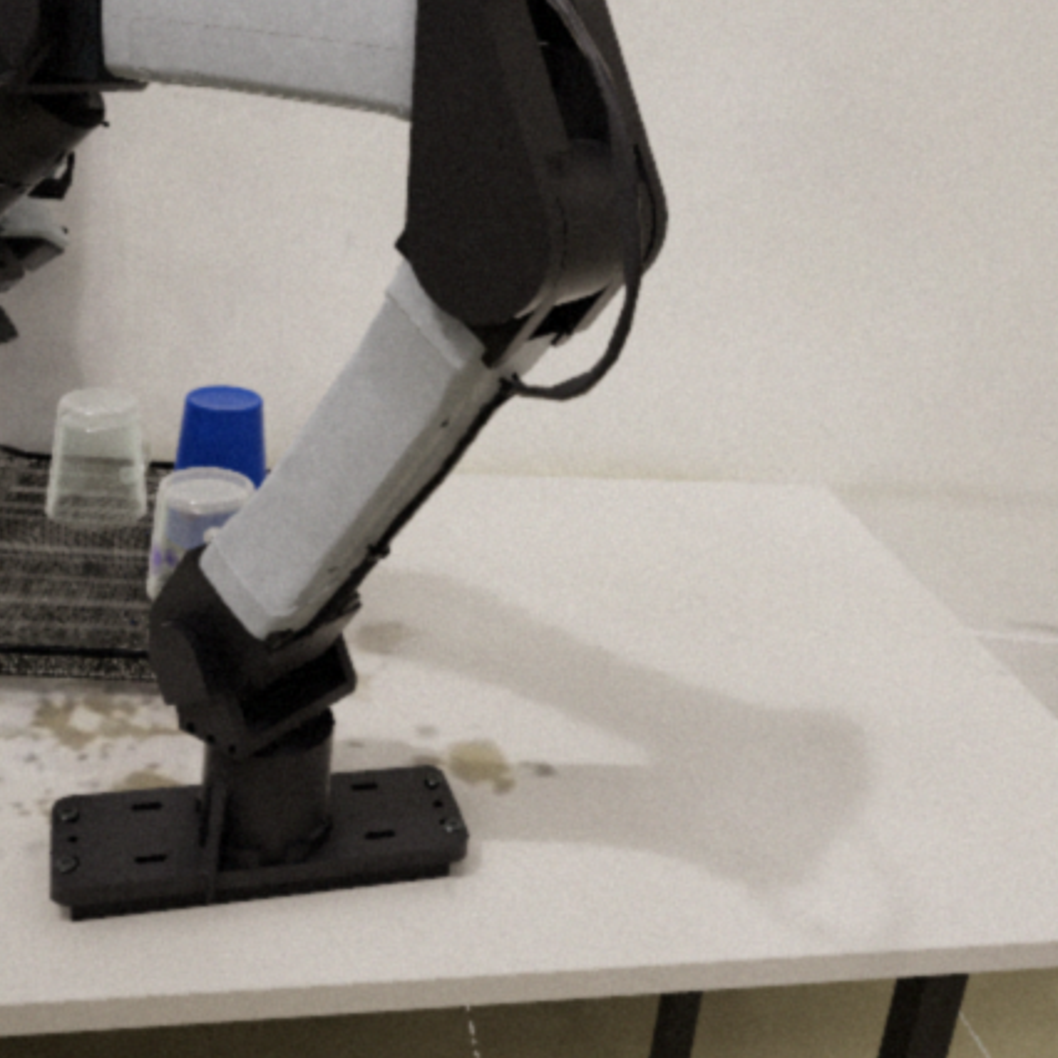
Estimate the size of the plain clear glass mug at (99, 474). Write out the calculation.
True size ≈ 10.5 cm
Edges: (93, 531), (110, 390)
Size in the image = sqrt((110 - 93)^2 + (531 - 390)^2) = 142 px
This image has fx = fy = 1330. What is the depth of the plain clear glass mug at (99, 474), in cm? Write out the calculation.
Depth = focal length * true size / size in the image = 1330 * 10.5 / 142 = 98.3 cm
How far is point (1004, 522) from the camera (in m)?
1.335
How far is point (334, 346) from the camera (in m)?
1.134
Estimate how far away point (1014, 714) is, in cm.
89.8
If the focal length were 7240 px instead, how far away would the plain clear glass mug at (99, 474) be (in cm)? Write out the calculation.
Depth = focal length * true size / size in the image = 7240 * 10.5 / 142 = 535.4 cm
